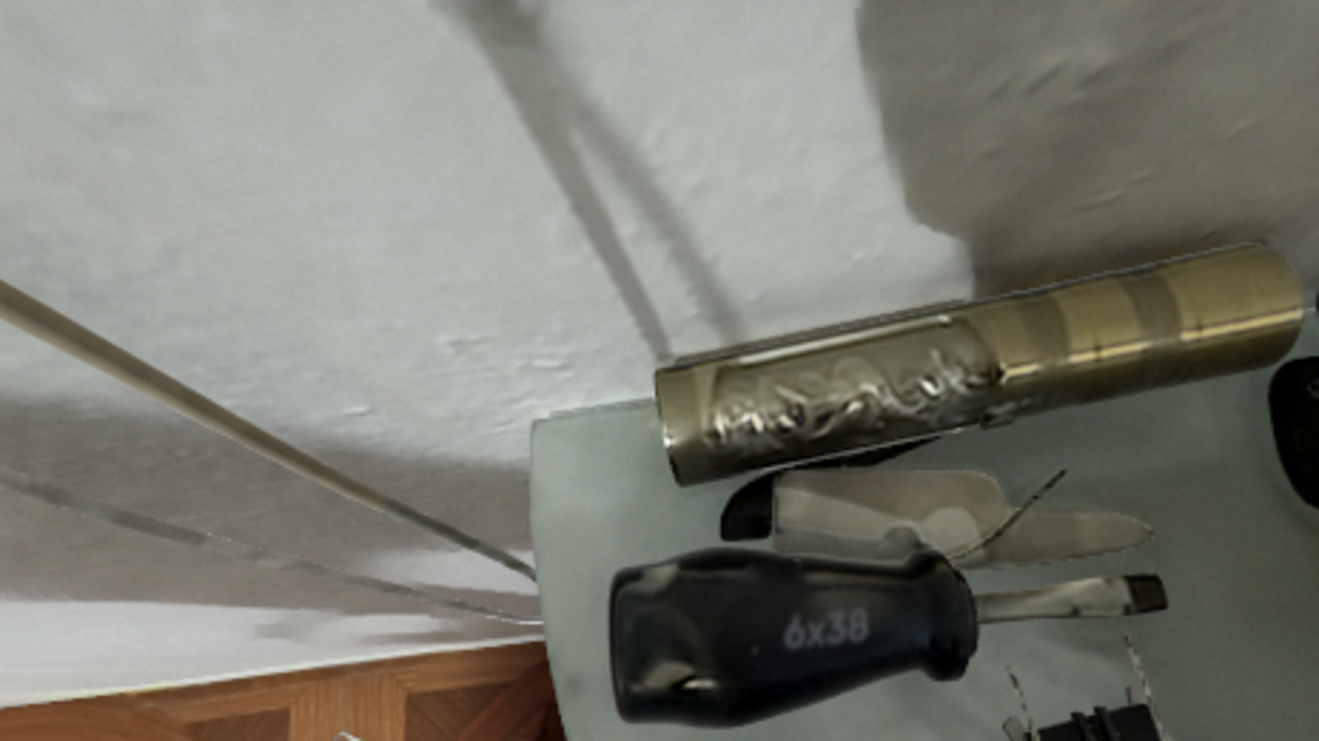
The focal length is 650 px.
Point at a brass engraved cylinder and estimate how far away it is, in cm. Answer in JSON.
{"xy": [1021, 334], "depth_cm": 10.8}
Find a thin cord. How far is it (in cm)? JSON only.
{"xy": [58, 337], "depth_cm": 6.3}
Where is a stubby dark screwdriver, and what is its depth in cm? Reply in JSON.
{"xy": [744, 622], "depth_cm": 9.3}
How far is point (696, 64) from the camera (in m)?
0.066
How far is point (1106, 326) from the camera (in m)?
0.107
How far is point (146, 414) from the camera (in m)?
0.117
